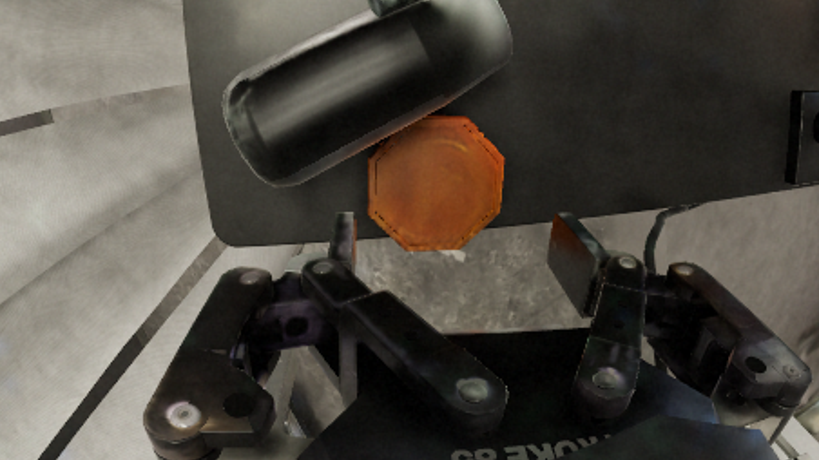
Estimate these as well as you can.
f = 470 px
range to the eight sided orange coaster near (446, 201) from gripper tips ... 4 cm
hand lateral shift for the surface at (274, 4) ... Left: 8 cm
the surface at (274, 4) along-axis offset from the jaw tips ... 6 cm
